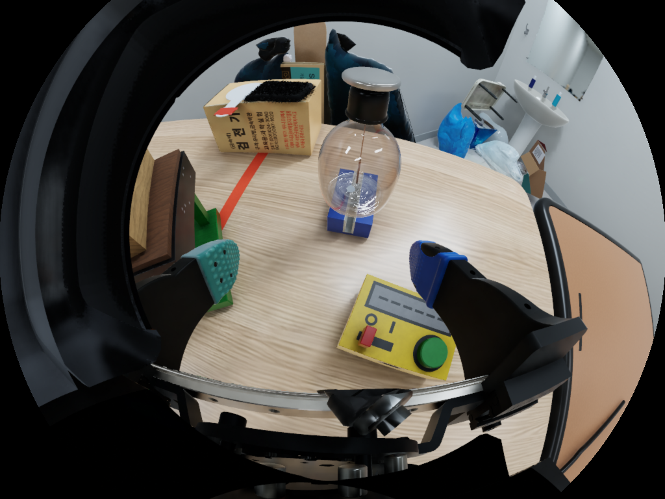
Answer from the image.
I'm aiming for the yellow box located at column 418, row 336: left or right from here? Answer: right
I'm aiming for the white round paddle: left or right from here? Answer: left
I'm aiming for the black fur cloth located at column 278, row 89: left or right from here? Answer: left
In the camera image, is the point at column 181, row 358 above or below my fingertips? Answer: below
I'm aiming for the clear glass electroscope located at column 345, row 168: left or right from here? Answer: right
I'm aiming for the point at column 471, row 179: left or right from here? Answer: right
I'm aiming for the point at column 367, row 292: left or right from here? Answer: right
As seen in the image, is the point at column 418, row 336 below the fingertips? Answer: yes
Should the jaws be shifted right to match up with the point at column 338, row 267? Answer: yes
